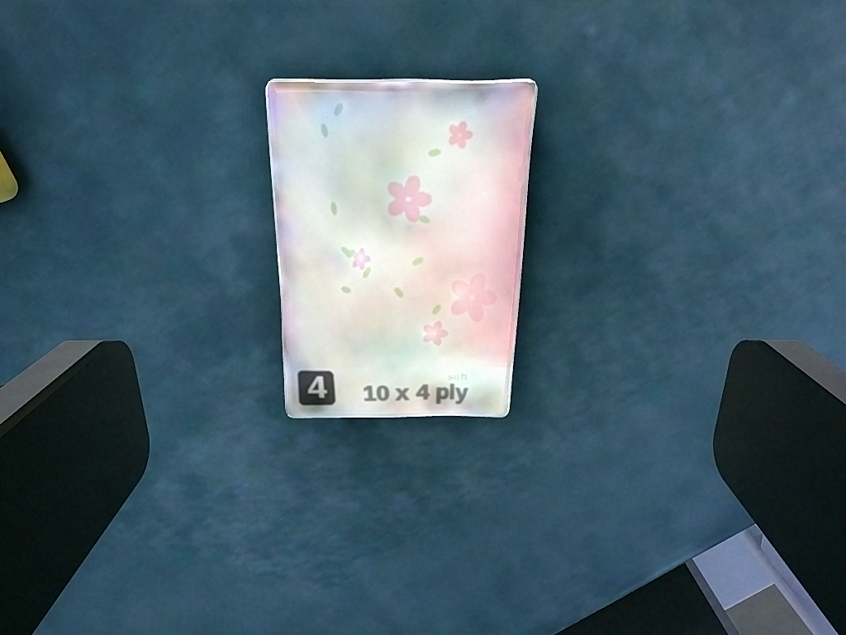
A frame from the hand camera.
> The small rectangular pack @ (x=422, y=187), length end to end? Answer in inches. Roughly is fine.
about 3 in
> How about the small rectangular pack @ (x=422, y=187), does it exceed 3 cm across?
yes
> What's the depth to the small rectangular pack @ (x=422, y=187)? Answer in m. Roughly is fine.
about 0.12 m
